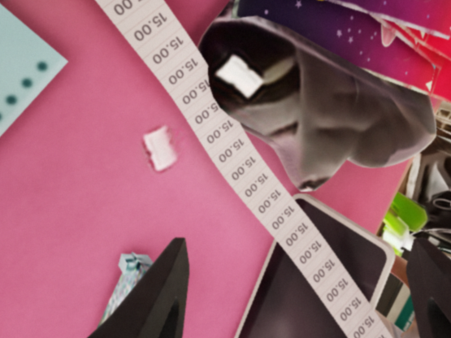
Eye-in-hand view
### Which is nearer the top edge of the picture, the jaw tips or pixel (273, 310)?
The jaw tips are closer to the top edge than pixel (273, 310).

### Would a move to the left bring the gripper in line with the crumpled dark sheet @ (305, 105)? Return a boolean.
false

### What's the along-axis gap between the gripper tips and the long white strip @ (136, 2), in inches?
Still 3 inches.

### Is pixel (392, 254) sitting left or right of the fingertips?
Right, that's it.

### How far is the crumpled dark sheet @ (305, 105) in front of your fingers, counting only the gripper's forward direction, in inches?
4 inches or so.

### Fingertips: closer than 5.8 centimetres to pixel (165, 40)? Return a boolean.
false

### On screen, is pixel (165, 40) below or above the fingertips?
Pixel (165, 40) appears above the fingertips in the frame.

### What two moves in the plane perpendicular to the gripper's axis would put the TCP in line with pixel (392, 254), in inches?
The gripper should go 3 inches right and 4 inches down.

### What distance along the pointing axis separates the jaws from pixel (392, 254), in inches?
Approximately 3 inches.

